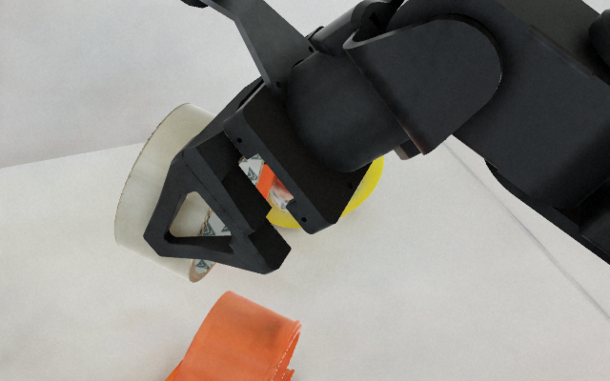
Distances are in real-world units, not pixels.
Measured point to point, the spot at (402,97) and the spot at (556,75) are 6 cm apart.
The range from the camera to the spot at (262,312) is 42 cm.
Between the spot at (85,215) and the spot at (556,75), the object deeper in the scene is the spot at (85,215).
Comparing how far the spot at (402,97) and the spot at (467,197) are from the camera, the farther is the spot at (467,197).
The range from the camera to the spot at (251,142) is 34 cm.
In camera coordinates, the spot at (127,15) has a depth of 63 cm.
The spot at (127,15) and the spot at (251,142) sit about 34 cm from each other.
distance from the spot at (467,197) to the spot at (85,215) is roughly 35 cm
